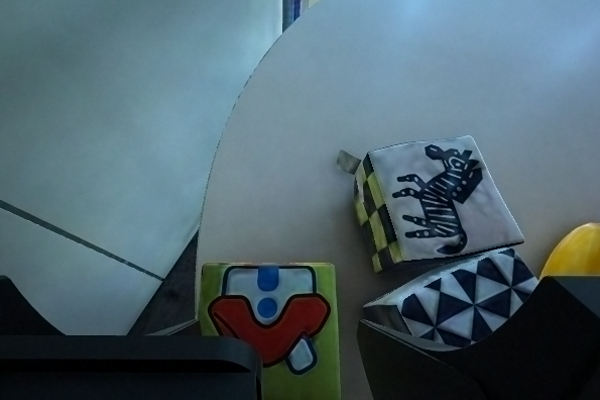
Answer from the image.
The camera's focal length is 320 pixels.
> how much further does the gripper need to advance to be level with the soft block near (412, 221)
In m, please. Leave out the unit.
0.064
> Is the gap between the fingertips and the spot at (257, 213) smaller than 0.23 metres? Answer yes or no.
yes
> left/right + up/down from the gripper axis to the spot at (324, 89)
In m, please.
0.048 to the right, 0.064 up
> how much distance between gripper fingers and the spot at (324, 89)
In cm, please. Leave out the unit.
26.6
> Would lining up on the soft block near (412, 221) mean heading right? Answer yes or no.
yes
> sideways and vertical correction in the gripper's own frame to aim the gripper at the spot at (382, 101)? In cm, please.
10.9 to the right, 5.4 up
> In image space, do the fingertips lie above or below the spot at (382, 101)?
below
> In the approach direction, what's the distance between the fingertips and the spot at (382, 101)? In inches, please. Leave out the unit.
9.5
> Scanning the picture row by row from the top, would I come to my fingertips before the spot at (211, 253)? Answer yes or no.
no
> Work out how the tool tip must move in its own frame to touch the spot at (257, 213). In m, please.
0.020 to the left, 0.025 down, 0.141 forward
